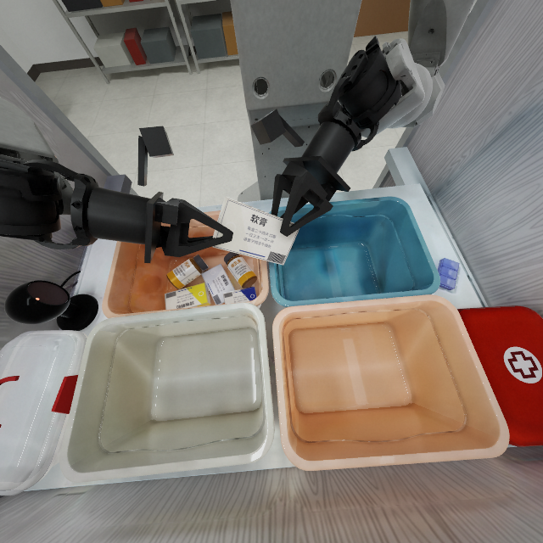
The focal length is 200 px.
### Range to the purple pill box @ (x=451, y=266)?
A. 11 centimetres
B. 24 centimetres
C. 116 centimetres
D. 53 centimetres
D. 53 centimetres

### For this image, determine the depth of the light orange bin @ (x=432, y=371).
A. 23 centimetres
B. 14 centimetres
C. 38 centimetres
C. 38 centimetres

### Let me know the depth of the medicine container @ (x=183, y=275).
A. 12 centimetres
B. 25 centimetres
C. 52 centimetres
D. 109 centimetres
C. 52 centimetres

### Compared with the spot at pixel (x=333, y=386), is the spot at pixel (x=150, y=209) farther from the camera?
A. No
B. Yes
A. No

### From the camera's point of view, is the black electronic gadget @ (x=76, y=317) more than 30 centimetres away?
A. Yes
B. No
A. Yes

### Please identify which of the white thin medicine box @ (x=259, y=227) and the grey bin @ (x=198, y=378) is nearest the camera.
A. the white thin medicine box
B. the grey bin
A. the white thin medicine box

